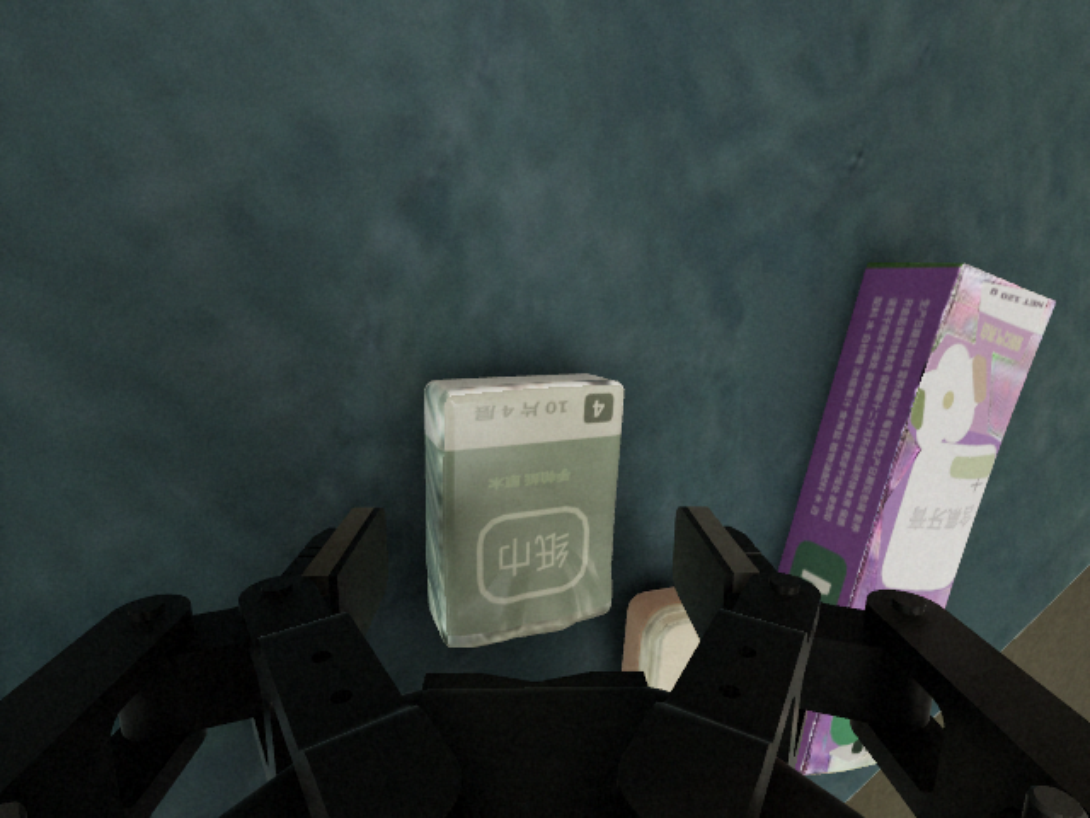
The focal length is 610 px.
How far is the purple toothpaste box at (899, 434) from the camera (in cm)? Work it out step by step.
Physical size ≈ 6.4 cm
Endpoints: (824, 407), (991, 468)
Size in the image = √((991 − 824)² + (468 − 407)²) = 178 px
Distance = focal length × physical size ÷ size in the image = 610 × 6.4 ÷ 178 = 21.9 cm
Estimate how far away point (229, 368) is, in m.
0.151
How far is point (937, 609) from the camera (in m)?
0.100
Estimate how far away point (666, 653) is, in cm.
19.5
